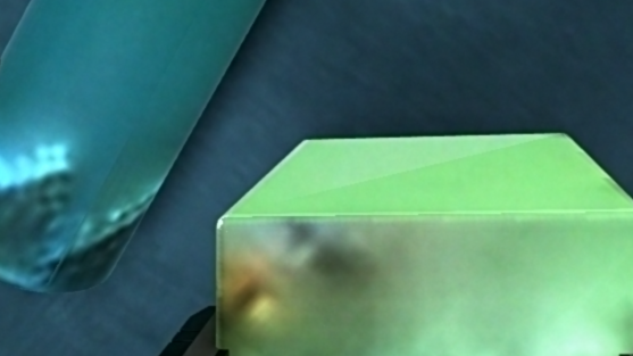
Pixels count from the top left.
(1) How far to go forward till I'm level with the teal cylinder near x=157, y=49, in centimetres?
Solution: Measured along the approach axis, the fingertips are short of the teal cylinder by 2.0 centimetres.
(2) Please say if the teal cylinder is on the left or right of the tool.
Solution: Aligning the TCP with the teal cylinder requires a shift to the left.
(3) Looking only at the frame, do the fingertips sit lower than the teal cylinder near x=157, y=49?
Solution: Yes.
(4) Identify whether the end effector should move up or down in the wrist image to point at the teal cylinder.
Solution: In the camera picture, the vertical way to aim at the teal cylinder is up.
